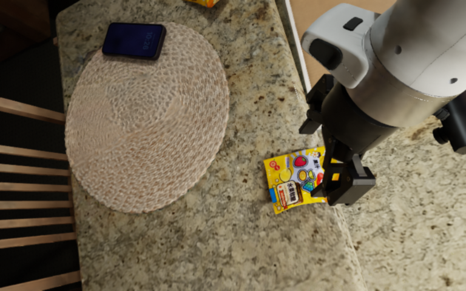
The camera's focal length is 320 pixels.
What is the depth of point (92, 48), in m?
0.72
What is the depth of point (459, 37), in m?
0.20
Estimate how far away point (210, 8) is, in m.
0.62
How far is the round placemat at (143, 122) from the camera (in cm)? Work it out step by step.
Actual span ≈ 37.8 cm
Opposite edges: (103, 204), (191, 28)
Span in pixels = sqrt((191 - 103)^2 + (204 - 28)^2) = 197 px
Depth = focal length * actual span / span in pixels = 320 * 37.8 / 197 = 61.4 cm
